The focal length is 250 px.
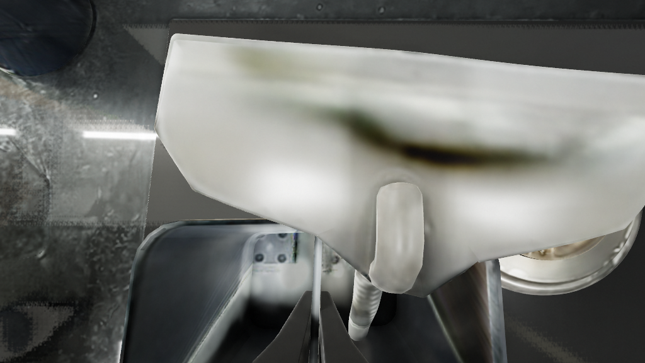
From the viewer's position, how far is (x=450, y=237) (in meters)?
0.074

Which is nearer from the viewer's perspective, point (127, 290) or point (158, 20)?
point (127, 290)

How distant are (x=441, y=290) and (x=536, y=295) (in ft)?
0.524

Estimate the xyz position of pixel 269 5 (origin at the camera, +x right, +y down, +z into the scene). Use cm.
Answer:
(-5.4, -17.9, 25.9)

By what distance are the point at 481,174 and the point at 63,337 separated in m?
0.338

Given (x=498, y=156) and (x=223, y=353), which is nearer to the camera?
(x=498, y=156)

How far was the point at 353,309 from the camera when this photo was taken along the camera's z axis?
123 millimetres

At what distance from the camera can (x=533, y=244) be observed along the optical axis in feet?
0.242

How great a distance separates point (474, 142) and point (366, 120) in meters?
0.032

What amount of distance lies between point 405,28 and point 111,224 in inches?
13.11

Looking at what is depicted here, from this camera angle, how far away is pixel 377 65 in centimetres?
7.8

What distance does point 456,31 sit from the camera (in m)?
0.244

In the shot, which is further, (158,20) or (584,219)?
(158,20)

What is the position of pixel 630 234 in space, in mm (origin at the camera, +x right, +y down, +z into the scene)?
(247, 42, 204)

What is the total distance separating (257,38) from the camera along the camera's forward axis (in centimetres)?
24.9

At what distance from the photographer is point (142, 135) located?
244 mm

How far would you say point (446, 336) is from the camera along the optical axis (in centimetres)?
11.1
